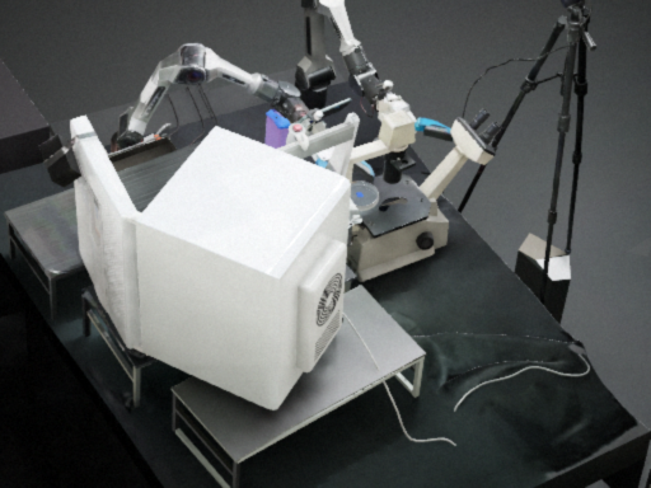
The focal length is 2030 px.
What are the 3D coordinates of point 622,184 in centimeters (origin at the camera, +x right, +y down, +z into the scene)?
(94.1, -18.7, 644.3)

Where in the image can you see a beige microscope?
[399,243]

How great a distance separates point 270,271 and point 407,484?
718mm

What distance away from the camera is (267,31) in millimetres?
6860

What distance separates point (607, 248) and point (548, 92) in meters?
0.72

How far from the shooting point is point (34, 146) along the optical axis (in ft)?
17.96

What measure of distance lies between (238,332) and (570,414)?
0.90 metres

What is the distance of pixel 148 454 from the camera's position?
4.62m

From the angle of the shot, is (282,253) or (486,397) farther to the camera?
(486,397)

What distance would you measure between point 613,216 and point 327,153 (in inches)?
62.52

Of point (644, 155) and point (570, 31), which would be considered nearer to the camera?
point (570, 31)

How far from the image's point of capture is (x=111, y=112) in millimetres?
5453

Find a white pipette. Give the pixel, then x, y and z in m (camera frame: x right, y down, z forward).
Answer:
(296, 132), at (-0.065, -0.254, 4.636)

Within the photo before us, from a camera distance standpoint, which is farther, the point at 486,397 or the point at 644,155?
the point at 644,155

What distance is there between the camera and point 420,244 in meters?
5.09

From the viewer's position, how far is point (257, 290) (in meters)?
4.25

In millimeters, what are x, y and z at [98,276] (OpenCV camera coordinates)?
(-519, 74, 4649)

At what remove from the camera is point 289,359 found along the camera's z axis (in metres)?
4.46

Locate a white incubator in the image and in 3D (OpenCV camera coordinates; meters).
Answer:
(256, 317), at (-0.147, 0.155, 4.317)

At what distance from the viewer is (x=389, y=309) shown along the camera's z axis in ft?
16.44
